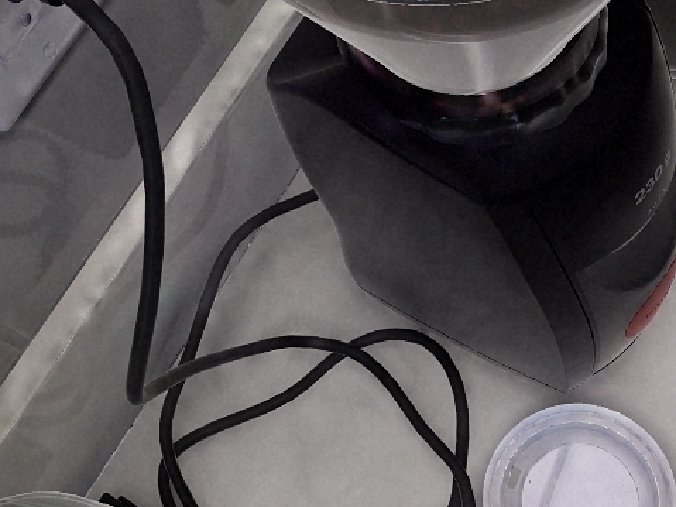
Q1. From the camera, how far is the white cup lid at pixel <596, 465>?
A) 23 cm B) 49 cm
A1. B) 49 cm

Q2. How far would I have to move to get from the point at <273, 175> to the white cup lid at pixel <596, 465> in a straight line?
A) 24 cm B) 6 cm C) 12 cm
A2. A) 24 cm

Q3. Could you check if the black coffee grinder at pixel <460, 132> is closer to the camera than 40 cm?
A) Yes B) No
A3. A) Yes

Q4. Can you estimate how far the point at <287, 92> is from the point at <212, 98>?
A) 6 cm B) 16 cm C) 10 cm D) 4 cm
A4. B) 16 cm

Q5. farther from camera: the point at <287, 92> than the point at <524, 466>?
A) Yes B) No
A5. B) No

Q6. Along the optical axis, what's the offset from the point at <414, 264> to the point at <273, 175>?
A) 7 cm B) 13 cm
A6. B) 13 cm

Q7. What's the length of the vector from the point at <450, 384> to the black coffee grinder at pixel <460, 132>?
A) 13 cm B) 22 cm
A7. B) 22 cm

Q8. Report the point-to-point distance between the point at <524, 466> and the point at <48, 372>.
A) 24 cm B) 13 cm C) 8 cm D) 4 cm
A8. A) 24 cm

